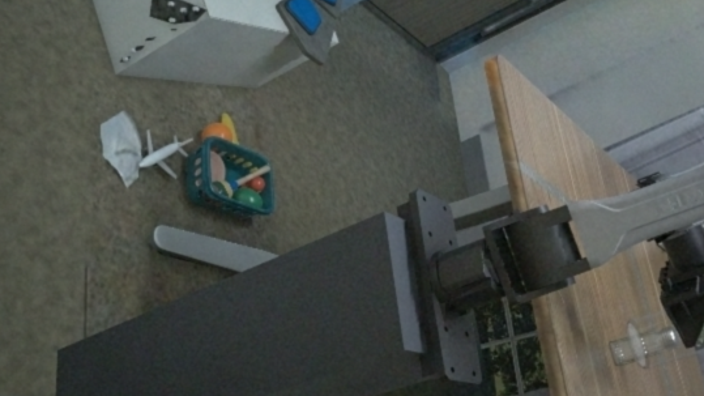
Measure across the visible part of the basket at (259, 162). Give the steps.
Physical size ≈ 21.3 cm
Edges: (186, 164), (274, 193)
Size in pixels = √((274 - 186)² + (193 - 164)²) = 93 px
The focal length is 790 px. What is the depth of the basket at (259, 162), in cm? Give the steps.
Distance from the camera = focal length × physical size / size in pixels = 790 × 21.3 / 93 = 180.9 cm
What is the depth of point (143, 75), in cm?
177.0
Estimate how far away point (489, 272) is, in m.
0.758
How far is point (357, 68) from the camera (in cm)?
266.0
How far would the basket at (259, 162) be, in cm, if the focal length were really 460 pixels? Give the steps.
Distance from the camera = focal length × physical size / size in pixels = 460 × 21.3 / 93 = 105.4 cm
